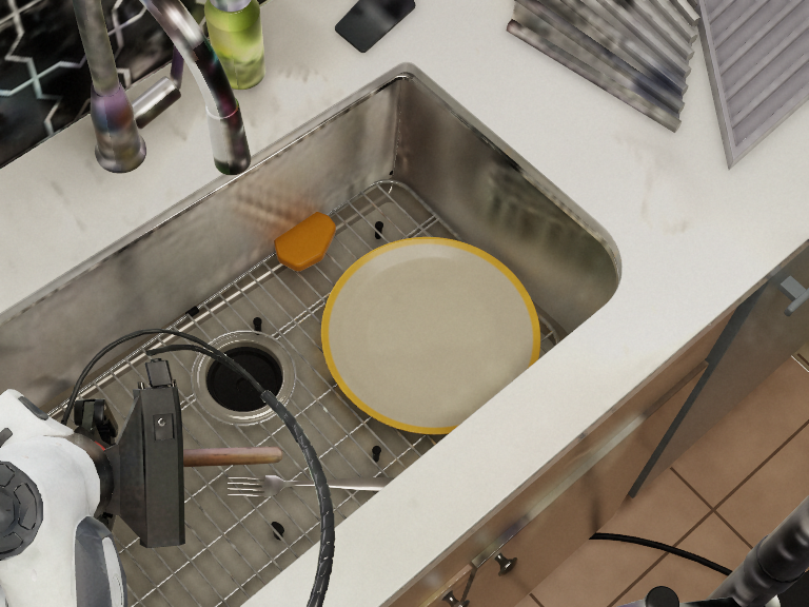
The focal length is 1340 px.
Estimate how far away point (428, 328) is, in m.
1.685
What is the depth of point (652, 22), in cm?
165.5
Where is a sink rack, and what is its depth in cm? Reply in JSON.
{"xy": [189, 315], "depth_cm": 167.9}
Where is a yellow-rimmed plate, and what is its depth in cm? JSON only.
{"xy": [396, 326], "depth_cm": 168.4}
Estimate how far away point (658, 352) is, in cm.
145.4
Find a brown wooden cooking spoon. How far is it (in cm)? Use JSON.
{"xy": [269, 457], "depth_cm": 130.5}
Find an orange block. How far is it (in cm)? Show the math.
Pixel: (292, 250)
Edges: (279, 262), (335, 225)
Apparent span = sqrt((335 - 279)**2 + (262 - 225)**2) = 67 px
Physical span ~ 8.7 cm
Distance = focal length * physical span / apparent span = 1340 * 8.7 / 67 = 174.0 cm
